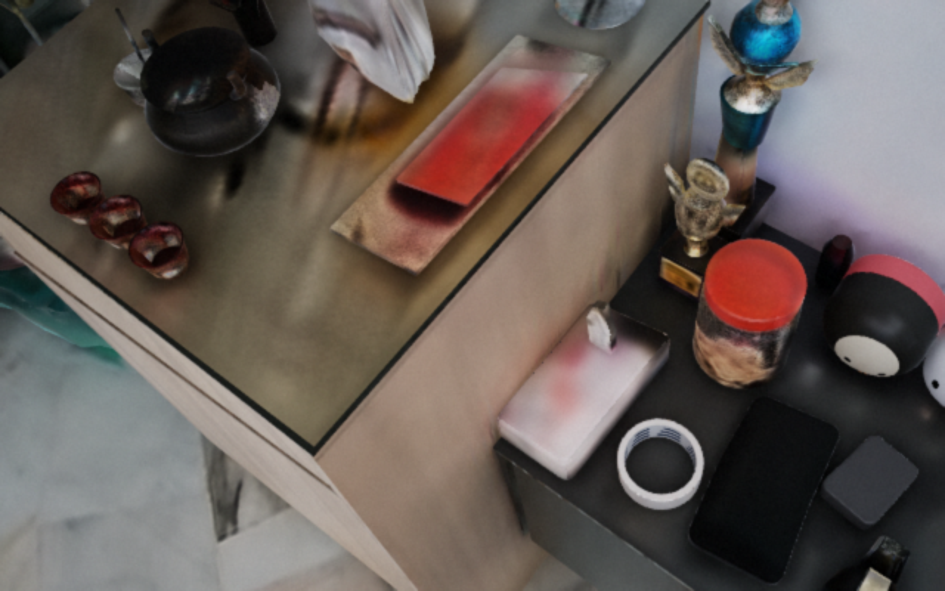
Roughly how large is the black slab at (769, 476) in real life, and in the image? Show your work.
Actual size ~ 19.3 cm
Opposite edges: (730, 565), (799, 409)
Size in the image = sqrt((799 - 730)**2 + (565 - 409)**2) = 171 px
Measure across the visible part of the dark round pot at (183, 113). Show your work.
Actual size ~ 12.9 cm
Opposite edges: (178, 153), (202, 26)
Size in the image = sqrt((202 - 178)**2 + (153 - 26)**2) = 129 px
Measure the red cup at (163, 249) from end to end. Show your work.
Actual size ~ 5.1 cm
Opposite edges: (128, 249), (187, 249)
Size in the image = 187 - 128 = 59 px
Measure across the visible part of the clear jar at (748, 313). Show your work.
Actual size ~ 10.2 cm
Opposite edges: (700, 301), (797, 326)
Size in the image = sqrt((797 - 700)**2 + (326 - 301)**2) = 100 px
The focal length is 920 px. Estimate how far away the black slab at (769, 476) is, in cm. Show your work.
Distance from the camera = focal length * actual size / size in the image = 920 * 19.3 / 171 = 103.8 cm
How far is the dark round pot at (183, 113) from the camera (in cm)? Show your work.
Distance from the camera = focal length * actual size / size in the image = 920 * 12.9 / 129 = 92.0 cm
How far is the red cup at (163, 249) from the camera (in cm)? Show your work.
Distance from the camera = focal length * actual size / size in the image = 920 * 5.1 / 59 = 79.5 cm
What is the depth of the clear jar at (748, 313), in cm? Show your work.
Distance from the camera = focal length * actual size / size in the image = 920 * 10.2 / 100 = 93.8 cm
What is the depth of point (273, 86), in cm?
89.4
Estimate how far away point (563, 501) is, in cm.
105.5
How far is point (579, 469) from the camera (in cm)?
103.0
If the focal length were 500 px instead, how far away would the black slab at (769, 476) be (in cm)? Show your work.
Distance from the camera = focal length * actual size / size in the image = 500 * 19.3 / 171 = 56.4 cm
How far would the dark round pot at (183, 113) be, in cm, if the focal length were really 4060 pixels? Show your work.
Distance from the camera = focal length * actual size / size in the image = 4060 * 12.9 / 129 = 406.0 cm
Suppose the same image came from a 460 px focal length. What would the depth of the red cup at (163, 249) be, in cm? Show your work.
Distance from the camera = focal length * actual size / size in the image = 460 * 5.1 / 59 = 39.8 cm
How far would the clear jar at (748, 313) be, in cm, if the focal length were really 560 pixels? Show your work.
Distance from the camera = focal length * actual size / size in the image = 560 * 10.2 / 100 = 57.1 cm
